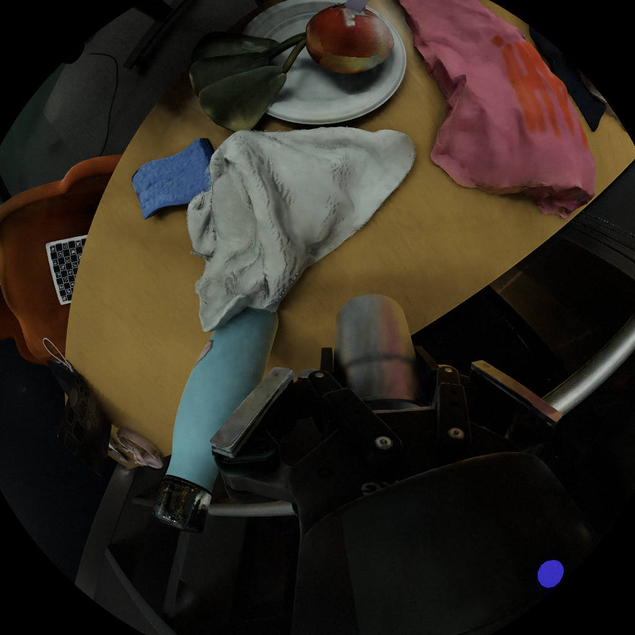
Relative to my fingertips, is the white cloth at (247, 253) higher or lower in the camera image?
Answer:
The white cloth at (247, 253) is higher in the camera image.
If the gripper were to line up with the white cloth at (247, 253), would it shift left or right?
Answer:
In the photo, the white cloth at (247, 253) is found to the left of the gripper.
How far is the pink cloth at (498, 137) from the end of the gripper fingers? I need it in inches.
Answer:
From the fingertips, the distance to the pink cloth at (498, 137) comes to 10 inches.
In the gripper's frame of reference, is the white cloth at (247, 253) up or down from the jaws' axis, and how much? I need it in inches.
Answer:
In the tool frame, the up-or-down offset from the tool line to the white cloth at (247, 253) is 3 inches up.
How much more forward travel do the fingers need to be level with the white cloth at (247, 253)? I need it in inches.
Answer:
The forward distance from the fingertips along the tool axis to the white cloth at (247, 253) is 3 inches.
